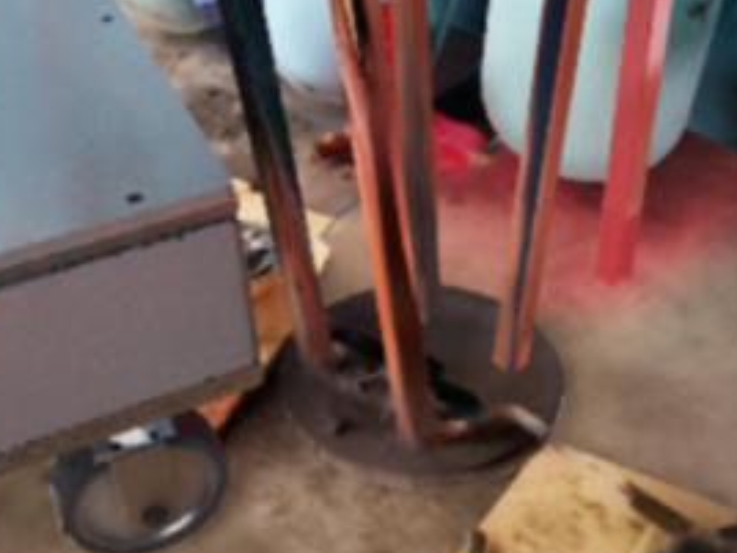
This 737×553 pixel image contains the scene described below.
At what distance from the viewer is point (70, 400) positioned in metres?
0.71

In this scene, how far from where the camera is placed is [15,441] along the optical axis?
715 mm

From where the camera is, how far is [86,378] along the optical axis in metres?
0.71

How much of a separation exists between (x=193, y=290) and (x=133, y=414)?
0.352 ft

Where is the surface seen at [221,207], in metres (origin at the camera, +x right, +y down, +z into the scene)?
(-0.091, -0.042, 0.681)

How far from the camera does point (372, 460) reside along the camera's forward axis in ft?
3.33

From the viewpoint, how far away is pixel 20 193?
0.68 m

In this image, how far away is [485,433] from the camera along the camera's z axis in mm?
1033

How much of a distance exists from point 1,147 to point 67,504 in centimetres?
30.9

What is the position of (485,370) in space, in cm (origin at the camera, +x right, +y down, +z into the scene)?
(11.6, 9.3, 109.7)

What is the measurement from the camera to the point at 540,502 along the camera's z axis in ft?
3.22

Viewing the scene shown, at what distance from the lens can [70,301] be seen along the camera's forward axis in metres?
0.67

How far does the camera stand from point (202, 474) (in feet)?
3.06

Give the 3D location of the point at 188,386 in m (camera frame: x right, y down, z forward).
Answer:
(-0.123, 0.075, 0.753)
